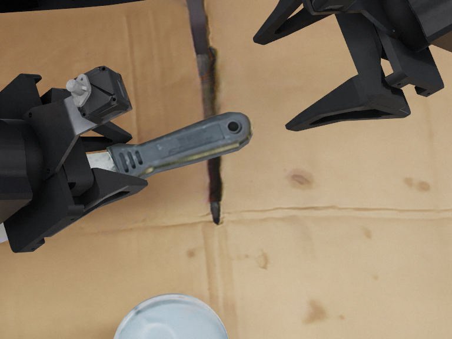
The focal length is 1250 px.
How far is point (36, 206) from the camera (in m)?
0.80
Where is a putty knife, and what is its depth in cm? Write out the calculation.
Pixel: (208, 138)
Opposite edges: (168, 133), (178, 167)
Size in the image = √((178 - 168)² + (167 - 133)²) = 35 px
Real size ≈ 2.5 cm
Depth = focal length × real size / size in the image = 1250 × 2.5 / 35 = 89.3 cm
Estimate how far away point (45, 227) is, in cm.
79.2
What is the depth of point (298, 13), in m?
0.87
